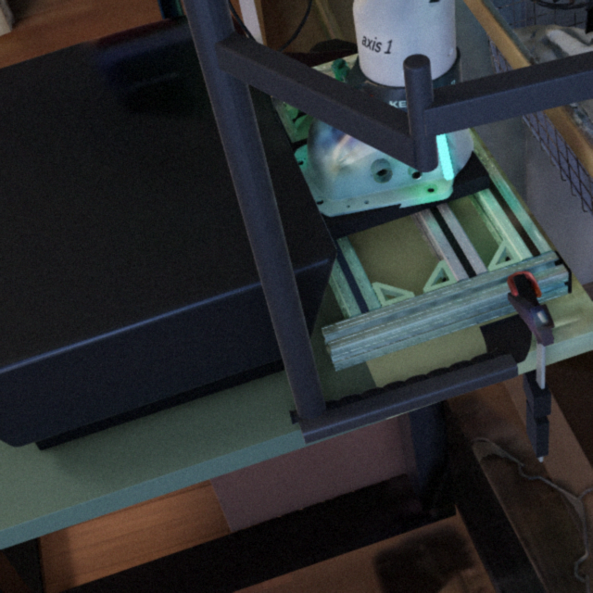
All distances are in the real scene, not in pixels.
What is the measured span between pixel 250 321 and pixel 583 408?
1.190 metres

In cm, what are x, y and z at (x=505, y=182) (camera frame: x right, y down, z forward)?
(25.1, -13.8, 124.1)

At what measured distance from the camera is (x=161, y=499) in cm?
207.2

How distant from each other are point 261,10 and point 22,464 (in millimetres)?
2314

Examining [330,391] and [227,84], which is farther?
[330,391]

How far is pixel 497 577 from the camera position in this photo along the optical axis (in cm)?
173.6

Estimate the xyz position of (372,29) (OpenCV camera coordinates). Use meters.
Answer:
(0.081, -0.285, 1.100)

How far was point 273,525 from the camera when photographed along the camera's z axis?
188.4 cm

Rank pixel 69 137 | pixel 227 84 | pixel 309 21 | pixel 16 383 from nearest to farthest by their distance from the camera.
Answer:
1. pixel 227 84
2. pixel 16 383
3. pixel 69 137
4. pixel 309 21

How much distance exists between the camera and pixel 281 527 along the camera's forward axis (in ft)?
6.163

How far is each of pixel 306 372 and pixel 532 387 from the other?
275 mm

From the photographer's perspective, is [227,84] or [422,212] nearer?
[227,84]

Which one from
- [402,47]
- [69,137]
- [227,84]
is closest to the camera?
[227,84]

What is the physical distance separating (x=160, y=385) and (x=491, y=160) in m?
0.501

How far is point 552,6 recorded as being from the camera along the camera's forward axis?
3.986ft

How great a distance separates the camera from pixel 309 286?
1040 mm

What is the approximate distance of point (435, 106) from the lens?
0.612 meters

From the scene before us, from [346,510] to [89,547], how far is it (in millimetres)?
529

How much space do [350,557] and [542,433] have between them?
0.845 meters

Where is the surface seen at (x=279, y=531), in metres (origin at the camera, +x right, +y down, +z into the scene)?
(-0.031, 0.426, 1.874)

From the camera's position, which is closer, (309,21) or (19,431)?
(19,431)

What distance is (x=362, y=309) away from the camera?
44.98 inches

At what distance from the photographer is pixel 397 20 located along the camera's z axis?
1074 millimetres
